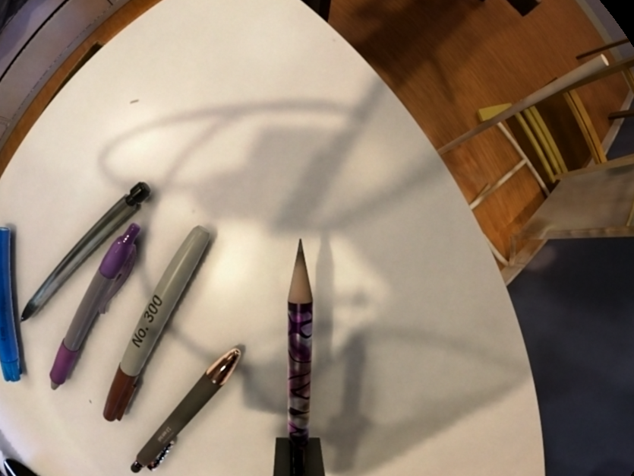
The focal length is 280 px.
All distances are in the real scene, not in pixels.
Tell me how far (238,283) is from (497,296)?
0.446 feet

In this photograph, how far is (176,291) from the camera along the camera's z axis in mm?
107

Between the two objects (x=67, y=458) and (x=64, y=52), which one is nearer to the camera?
(x=67, y=458)

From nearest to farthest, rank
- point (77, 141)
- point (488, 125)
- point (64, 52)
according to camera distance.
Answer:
point (77, 141)
point (488, 125)
point (64, 52)

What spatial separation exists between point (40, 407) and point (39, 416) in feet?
0.048

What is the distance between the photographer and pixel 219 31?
4.45 inches

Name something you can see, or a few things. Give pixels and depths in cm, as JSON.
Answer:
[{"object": "grey marker", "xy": [162, 295], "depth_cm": 10.4}, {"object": "thin dark grey pen", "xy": [55, 278], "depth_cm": 10.2}, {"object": "blue marker", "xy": [1, 265], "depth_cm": 9.5}, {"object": "dark grey writing utensil", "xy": [200, 393], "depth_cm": 10.8}]

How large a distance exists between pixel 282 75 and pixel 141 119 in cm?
7.4

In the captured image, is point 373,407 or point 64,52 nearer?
point 373,407

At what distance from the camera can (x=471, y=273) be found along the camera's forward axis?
0.416 ft

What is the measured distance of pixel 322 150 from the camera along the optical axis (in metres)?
0.119

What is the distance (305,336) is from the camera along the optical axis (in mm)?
80

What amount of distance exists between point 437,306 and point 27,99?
174.1 cm

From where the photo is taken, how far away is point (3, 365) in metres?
0.089

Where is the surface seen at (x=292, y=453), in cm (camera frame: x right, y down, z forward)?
(-0.7, 7.7, 7.8)

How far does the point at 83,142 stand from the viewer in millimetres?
110

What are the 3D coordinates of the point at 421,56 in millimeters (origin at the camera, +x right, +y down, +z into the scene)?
(409, -693, 859)

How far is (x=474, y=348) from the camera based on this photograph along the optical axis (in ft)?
0.423
